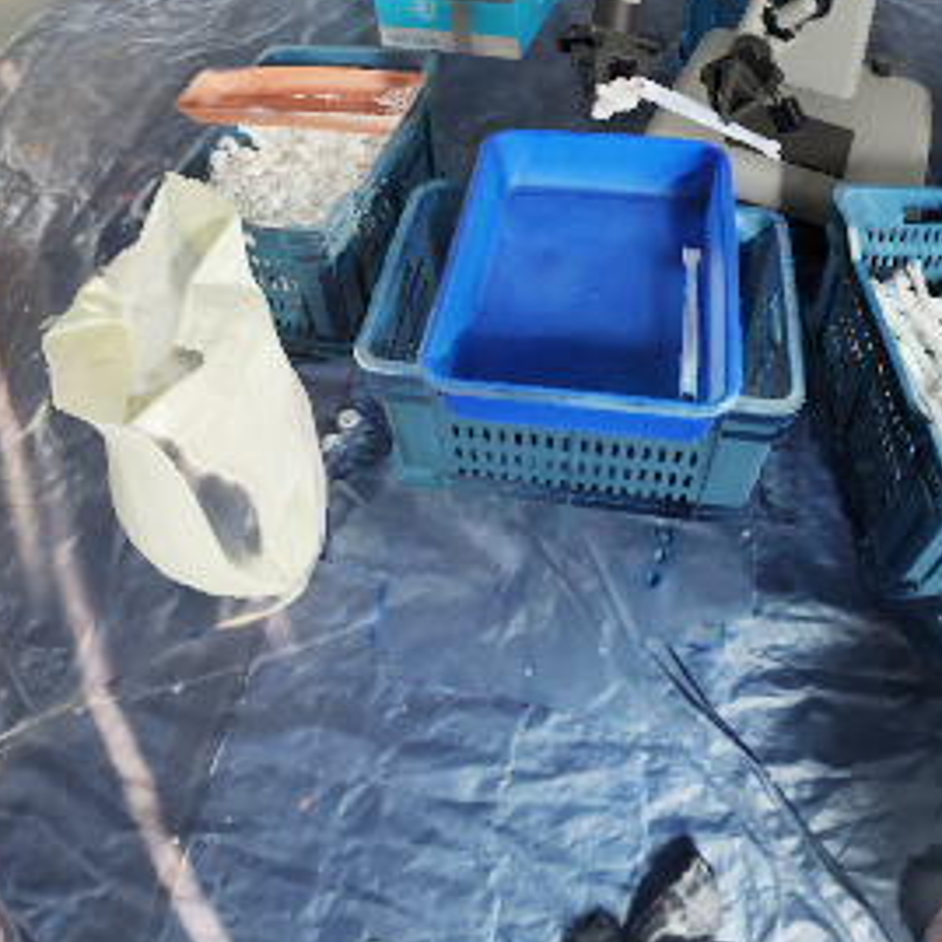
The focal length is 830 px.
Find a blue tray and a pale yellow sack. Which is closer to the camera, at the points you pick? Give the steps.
Blue tray: pixel (572, 351), depth ≈ 92.7 cm
Pale yellow sack: pixel (187, 407), depth ≈ 84.2 cm
Compare the depths: 84.2 < 92.7
Closer to the camera: pale yellow sack
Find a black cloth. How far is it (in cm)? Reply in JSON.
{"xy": [667, 929], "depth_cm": 72.4}
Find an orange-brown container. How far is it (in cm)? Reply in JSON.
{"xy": [355, 92], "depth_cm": 130.8}
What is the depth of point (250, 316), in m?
0.916
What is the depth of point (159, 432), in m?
0.817
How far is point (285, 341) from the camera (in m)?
1.323
